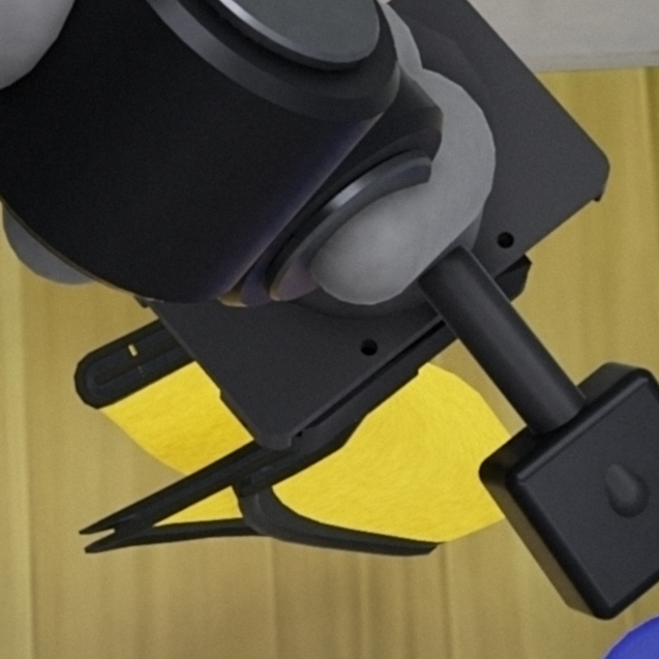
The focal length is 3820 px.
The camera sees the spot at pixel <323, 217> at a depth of 0.74 m.
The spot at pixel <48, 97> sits 0.68 m from the camera.
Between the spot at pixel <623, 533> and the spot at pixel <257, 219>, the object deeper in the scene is the spot at pixel <623, 533>.
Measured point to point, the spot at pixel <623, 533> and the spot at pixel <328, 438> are 0.08 m apart.
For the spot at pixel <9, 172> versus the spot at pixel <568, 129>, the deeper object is the spot at pixel <568, 129>.
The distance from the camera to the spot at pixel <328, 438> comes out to 0.87 m.
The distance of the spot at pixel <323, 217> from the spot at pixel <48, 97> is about 0.08 m.
